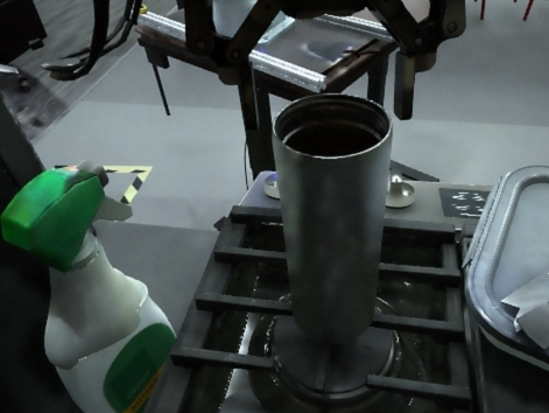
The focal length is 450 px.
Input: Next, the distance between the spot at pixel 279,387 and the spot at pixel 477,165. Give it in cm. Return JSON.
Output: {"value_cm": 188.1}
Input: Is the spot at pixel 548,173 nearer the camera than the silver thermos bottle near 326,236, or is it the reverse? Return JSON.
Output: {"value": "silver thermos bottle near 326,236"}
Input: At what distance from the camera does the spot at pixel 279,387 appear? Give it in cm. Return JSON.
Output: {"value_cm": 41.1}
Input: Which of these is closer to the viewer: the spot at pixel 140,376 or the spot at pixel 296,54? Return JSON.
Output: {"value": "spot at pixel 140,376"}
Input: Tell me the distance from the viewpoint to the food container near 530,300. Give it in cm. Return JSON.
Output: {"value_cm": 32.3}
